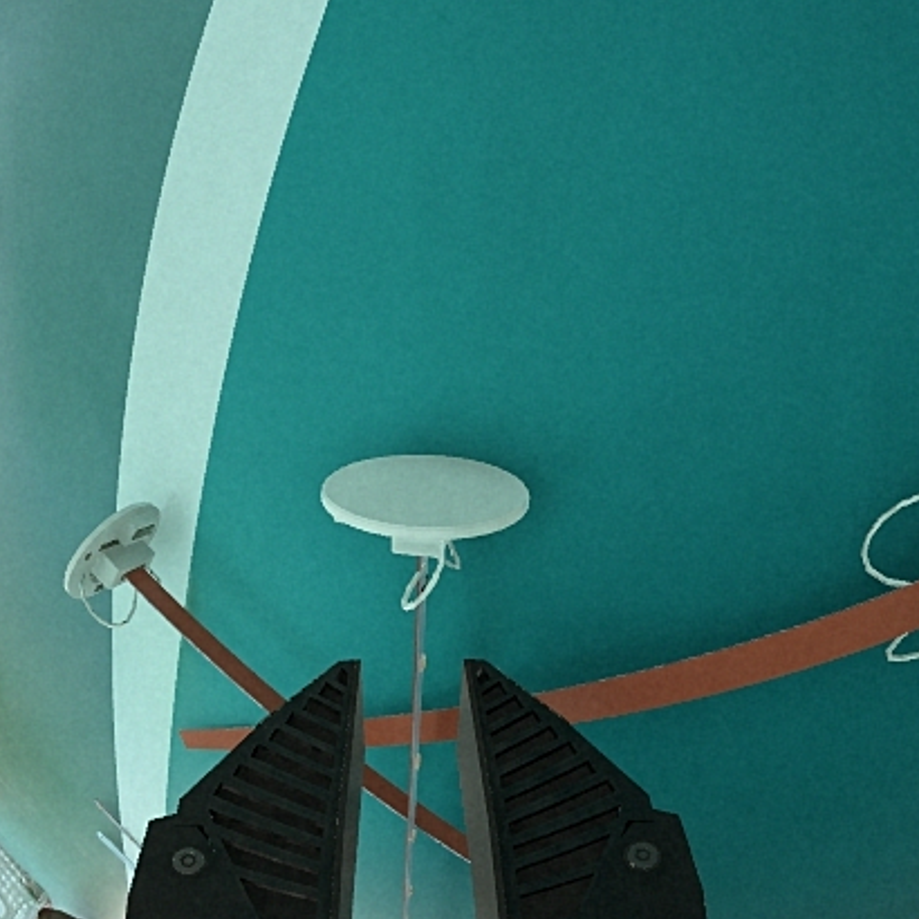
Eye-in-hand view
The fingertips would draw even with the led strip at pixel 420,514 after a forward move of eight millimetres.
Seen from the gripper's frame, the fingertips reach point 388,729 by moving five millimetres to the left, forty-three millimetres down and thirty-six millimetres forward.
For the fingers to line up with point 375,734, the hand should shift ten millimetres to the left.
The along-axis distance from the fingertips to point 379,781 works out to thirty-four millimetres.
For the fingertips to be even with point 375,734, the arm must advance thirty-eight millimetres.
The up/down move of the end effector in its own frame that lines it up with the led strip at pixel 420,514 is forty-two millimetres up.
